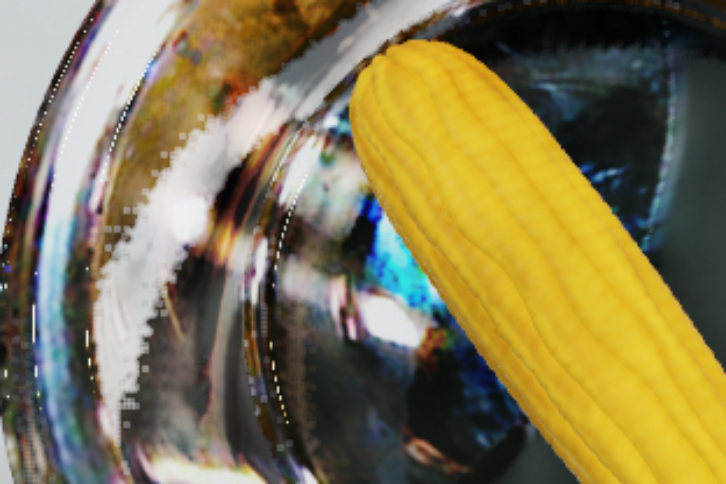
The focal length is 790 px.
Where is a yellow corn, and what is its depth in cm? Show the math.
Position in the image: (524, 194)
Edges: (474, 346), (628, 233)
Apparent size = √((628 − 474)² + (346 − 233)²) = 191 px
Real size ≈ 5.0 cm
Depth = focal length × real size / apparent size = 790 × 5.0 / 191 = 20.7 cm
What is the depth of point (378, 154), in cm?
22.8
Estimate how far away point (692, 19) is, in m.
0.26
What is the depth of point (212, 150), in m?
0.24
